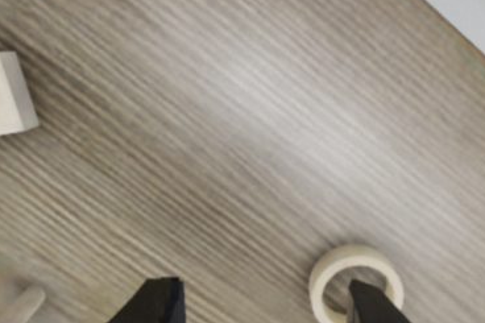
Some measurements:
- Is the spot at (x=8, y=77) on the gripper's line, within 0.05 metres? (yes/no)
= No
- Does the end effector need a leftward or rightward shift to align with the thin wooden peg near (x=13, y=317)?
= left
- If we only count the gripper's forward direction, how far is the thin wooden peg near (x=13, y=317) from the fingertips? Measure in metres. Leave out the unit.
= 0.040
- Relative to the claw's center line in the wrist camera, how far up or down is the thin wooden peg near (x=13, y=317)? Measure in metres. Leave out the unit. Use signs: + is down.
= 0.023
